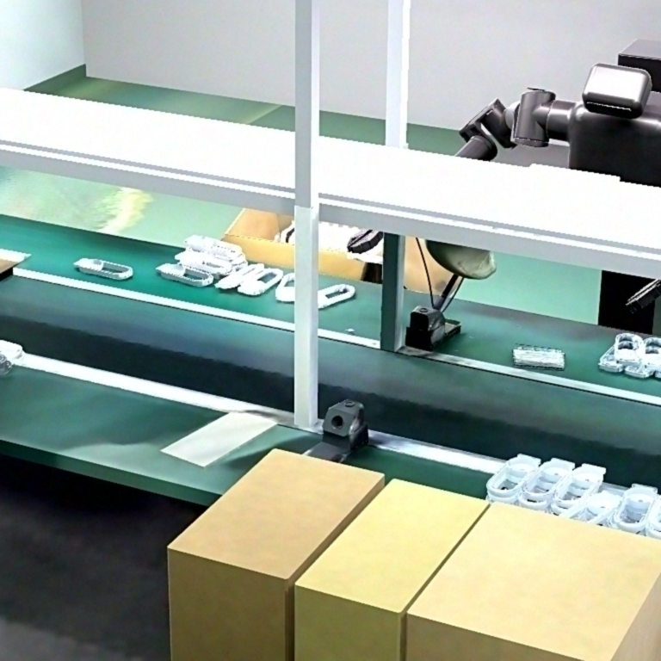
> How far is it from the grey post at (391, 244) over to the spot at (272, 324), in meters?
approximately 0.4 m
> From the camera, how far is the tool stand at (440, 328), in meters?
approximately 4.1 m
> Please compute the straight-line distance between the tool stand at (440, 328) and the spot at (451, 620). Measure in meters.
approximately 1.5 m
> Ranking the grey post at (391, 244) and the spot at (374, 532) by distance from the camera, which comes out farther?
the grey post at (391, 244)
